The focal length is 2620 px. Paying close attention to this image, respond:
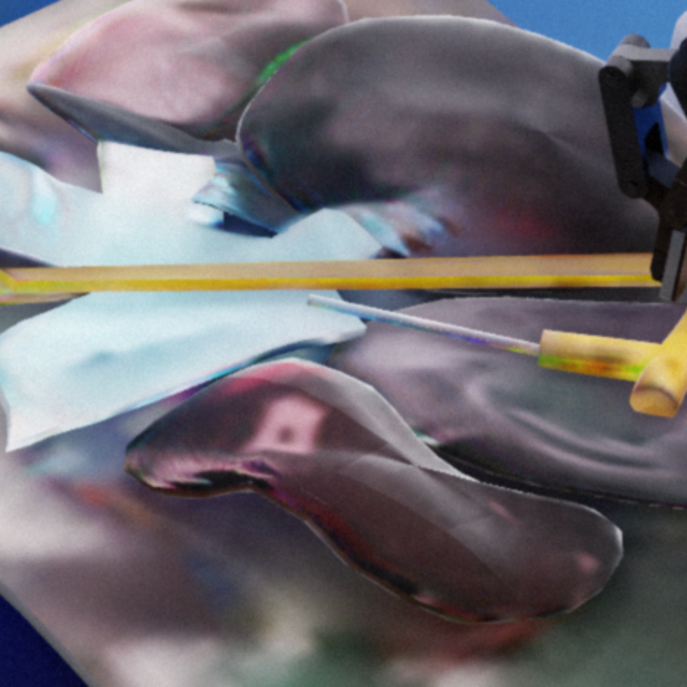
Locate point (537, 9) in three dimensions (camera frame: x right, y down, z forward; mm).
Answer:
(149, -256, 2018)

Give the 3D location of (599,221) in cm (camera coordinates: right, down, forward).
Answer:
(10.7, -5.1, 109.2)

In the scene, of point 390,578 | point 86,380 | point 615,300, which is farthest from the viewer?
point 615,300

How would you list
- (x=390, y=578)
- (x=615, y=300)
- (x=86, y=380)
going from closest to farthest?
(x=390, y=578) < (x=86, y=380) < (x=615, y=300)

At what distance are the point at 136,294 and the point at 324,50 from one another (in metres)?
0.17

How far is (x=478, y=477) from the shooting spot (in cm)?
101.2

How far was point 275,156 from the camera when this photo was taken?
1.12 metres

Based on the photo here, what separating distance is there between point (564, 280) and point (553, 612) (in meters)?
0.18

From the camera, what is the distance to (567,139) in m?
1.12

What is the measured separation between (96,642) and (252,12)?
394 mm

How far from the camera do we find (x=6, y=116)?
1.18 meters

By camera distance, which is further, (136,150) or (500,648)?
(136,150)

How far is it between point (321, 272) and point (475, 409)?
0.318 feet

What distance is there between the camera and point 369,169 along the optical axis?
1113 mm

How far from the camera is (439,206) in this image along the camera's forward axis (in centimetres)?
109.0

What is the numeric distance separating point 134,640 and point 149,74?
1.080 ft

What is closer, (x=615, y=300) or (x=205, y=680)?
(x=205, y=680)

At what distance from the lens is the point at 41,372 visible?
3.295ft

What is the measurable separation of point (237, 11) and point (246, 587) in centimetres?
36.6

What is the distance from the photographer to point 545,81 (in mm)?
1163

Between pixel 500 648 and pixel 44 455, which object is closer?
pixel 500 648

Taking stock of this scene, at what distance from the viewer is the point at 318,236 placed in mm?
1098

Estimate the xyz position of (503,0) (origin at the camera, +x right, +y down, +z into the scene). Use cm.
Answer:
(12.3, -26.3, 201.9)
